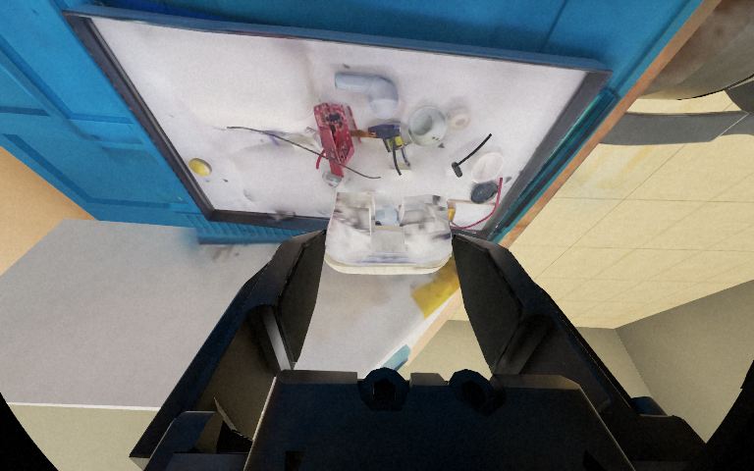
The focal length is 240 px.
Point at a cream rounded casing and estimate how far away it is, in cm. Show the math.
Location: (352, 232)
Endpoints: (327, 232), (451, 236)
Apparent span = √((451 - 327)² + (236 - 232)²) = 124 px
Real span ≈ 5.1 cm
Distance = focal length · real span / apparent span = 240 · 5.1 / 124 = 9.9 cm
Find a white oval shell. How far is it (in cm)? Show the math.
Location: (485, 165)
Endpoints: (479, 183), (495, 151)
Apparent span = √((495 - 479)² + (183 - 151)²) = 36 px
Real span ≈ 1.7 cm
Distance = focal length · real span / apparent span = 240 · 1.7 / 36 = 11.3 cm
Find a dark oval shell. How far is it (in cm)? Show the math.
Location: (485, 189)
Endpoints: (469, 195), (498, 190)
Apparent span = √((498 - 469)² + (195 - 190)²) = 29 px
Real span ≈ 1.6 cm
Distance = focal length · real span / apparent span = 240 · 1.6 / 29 = 13.2 cm
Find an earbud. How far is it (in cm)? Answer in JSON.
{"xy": [382, 95], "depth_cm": 9.2}
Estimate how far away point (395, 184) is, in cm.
13.8
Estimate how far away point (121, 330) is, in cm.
13.0
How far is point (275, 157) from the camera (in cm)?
12.6
